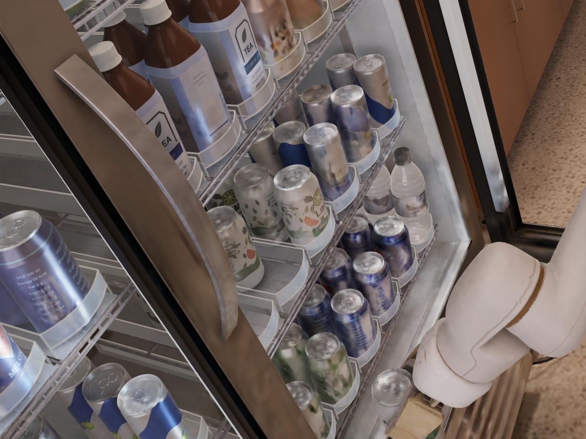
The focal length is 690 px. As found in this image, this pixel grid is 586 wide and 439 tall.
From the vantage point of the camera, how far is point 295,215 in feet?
3.211

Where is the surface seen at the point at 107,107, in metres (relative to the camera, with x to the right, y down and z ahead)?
(-0.142, -0.086, 0.529)

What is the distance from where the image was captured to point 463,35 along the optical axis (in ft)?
3.595

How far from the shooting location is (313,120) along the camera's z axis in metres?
1.106

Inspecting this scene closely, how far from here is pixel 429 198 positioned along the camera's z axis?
1369 mm

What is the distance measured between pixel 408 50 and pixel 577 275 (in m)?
0.624

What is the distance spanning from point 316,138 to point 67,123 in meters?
0.529

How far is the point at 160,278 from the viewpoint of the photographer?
614 mm

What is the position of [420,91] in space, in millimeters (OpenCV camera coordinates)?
(222, -222, 1203)

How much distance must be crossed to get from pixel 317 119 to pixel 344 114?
5.2cm

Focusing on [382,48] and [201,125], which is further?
[382,48]

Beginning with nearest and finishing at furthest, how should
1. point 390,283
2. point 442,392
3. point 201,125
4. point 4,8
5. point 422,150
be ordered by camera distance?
point 4,8, point 442,392, point 201,125, point 390,283, point 422,150

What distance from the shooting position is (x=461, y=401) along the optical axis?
0.747 metres

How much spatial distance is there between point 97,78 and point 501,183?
89.7 centimetres

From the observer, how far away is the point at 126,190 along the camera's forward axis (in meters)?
0.578

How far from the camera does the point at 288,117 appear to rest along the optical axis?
1.118 m

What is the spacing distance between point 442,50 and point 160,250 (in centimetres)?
69.1

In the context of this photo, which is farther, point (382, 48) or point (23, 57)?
point (382, 48)

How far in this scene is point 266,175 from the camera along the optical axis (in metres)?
0.999

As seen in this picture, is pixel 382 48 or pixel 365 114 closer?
pixel 365 114

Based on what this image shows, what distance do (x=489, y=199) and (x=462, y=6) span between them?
1.185ft

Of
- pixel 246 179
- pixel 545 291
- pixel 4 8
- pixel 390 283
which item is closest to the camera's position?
pixel 4 8

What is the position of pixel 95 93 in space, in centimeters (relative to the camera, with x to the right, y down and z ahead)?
(-15.0, -9.6, 52.6)
